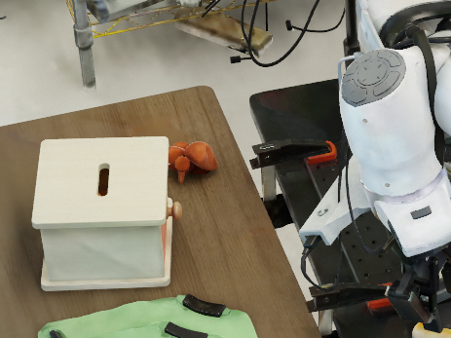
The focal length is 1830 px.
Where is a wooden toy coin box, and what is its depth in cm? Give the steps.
Location: (105, 255)
Edge pixels: (104, 138), (109, 288)
Apparent span = sqrt((109 - 104)**2 + (288 - 138)**2) = 150 px
Real span ~ 18.1 cm
Depth = focal length * real span / apparent span = 1830 * 18.1 / 150 = 220.8 cm
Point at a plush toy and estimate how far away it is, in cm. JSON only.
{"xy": [201, 157], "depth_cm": 227.1}
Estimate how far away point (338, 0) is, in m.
3.796
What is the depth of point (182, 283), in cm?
216.9
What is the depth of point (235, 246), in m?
2.217
